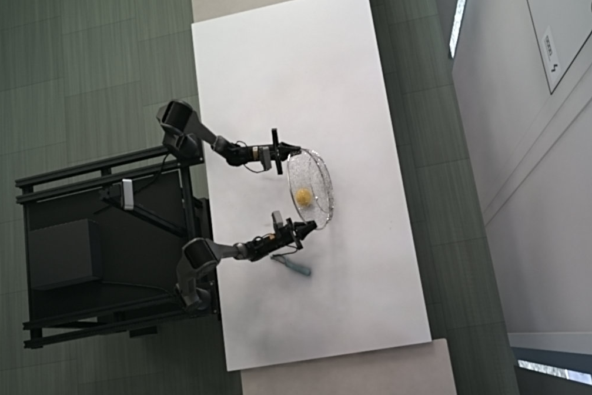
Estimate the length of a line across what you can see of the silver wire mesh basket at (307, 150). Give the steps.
Physical span ≈ 27.0 cm
Opposite edges: (310, 150), (327, 224)
Apparent span = √((327 − 310)² + (224 − 150)²) = 76 px
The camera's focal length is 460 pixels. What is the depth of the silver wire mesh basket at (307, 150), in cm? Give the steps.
Distance = focal length × physical span ÷ apparent span = 460 × 27.0 ÷ 76 = 163.4 cm
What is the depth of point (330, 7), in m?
1.87
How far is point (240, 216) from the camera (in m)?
1.78
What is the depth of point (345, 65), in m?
1.82
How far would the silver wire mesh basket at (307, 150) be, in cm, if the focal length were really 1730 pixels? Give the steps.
Distance = focal length × physical span ÷ apparent span = 1730 × 27.0 ÷ 76 = 614.6 cm
